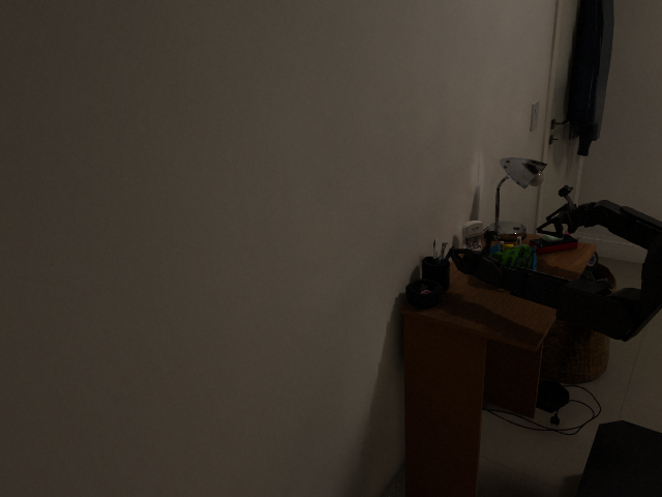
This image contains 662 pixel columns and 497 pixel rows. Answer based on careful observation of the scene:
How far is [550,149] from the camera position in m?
2.645

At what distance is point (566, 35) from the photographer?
8.149 ft

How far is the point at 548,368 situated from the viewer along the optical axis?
92.37 inches

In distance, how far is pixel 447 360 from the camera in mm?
1472

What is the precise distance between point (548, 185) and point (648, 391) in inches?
43.49

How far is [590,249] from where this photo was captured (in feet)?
5.807

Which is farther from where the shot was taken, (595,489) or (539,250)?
(539,250)

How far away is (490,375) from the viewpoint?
87.48 inches

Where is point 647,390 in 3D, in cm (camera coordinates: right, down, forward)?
(140.3, 63.2, 228.6)

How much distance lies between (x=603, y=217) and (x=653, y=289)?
47.2 centimetres

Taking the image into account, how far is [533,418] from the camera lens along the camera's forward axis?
2.175 m

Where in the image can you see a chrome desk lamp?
(534,175)

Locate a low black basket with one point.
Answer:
[414,293]

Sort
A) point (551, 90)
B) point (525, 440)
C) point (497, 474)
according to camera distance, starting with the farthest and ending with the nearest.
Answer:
point (551, 90)
point (525, 440)
point (497, 474)

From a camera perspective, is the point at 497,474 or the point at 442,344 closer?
the point at 442,344

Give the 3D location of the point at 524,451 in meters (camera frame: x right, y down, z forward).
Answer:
(0.759, 0.795, 2.014)

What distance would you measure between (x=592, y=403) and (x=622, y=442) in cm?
56.5

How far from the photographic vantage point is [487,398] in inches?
89.59

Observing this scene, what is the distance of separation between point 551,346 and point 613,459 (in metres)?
0.705

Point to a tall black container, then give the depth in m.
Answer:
[444, 275], 1.537 m
